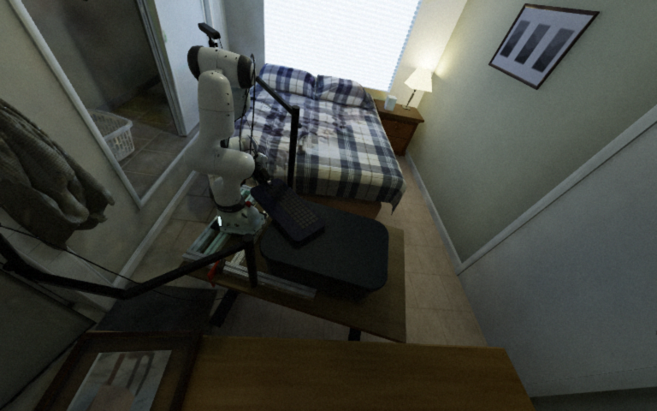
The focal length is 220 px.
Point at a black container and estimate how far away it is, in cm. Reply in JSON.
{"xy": [336, 259], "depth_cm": 85.8}
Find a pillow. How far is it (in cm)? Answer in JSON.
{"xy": [335, 93], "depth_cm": 252.4}
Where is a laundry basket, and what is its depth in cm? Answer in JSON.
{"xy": [122, 153], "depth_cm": 174.7}
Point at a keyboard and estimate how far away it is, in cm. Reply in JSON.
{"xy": [277, 200], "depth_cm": 98.8}
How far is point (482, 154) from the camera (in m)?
1.959
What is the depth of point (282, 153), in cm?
167.7
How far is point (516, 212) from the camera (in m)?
1.586
